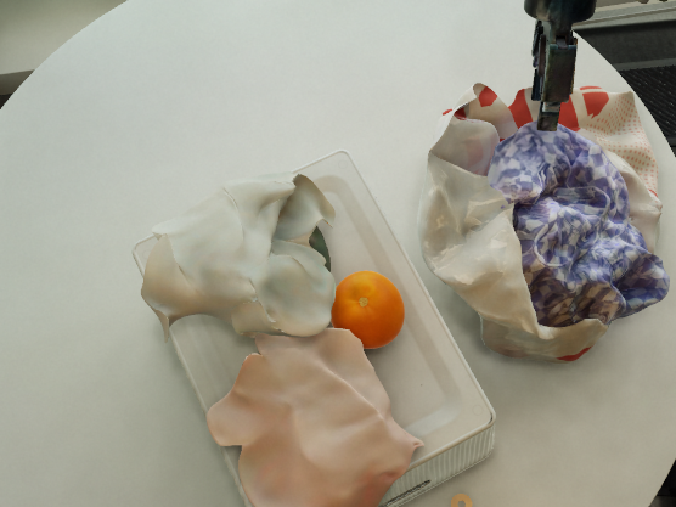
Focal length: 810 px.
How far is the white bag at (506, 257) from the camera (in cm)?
97.9
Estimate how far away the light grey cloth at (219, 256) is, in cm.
79.6
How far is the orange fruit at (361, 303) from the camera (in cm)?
81.0
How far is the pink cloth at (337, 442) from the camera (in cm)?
78.9
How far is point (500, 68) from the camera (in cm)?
113.2
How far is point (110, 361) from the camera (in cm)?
100.2
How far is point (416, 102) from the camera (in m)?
1.116
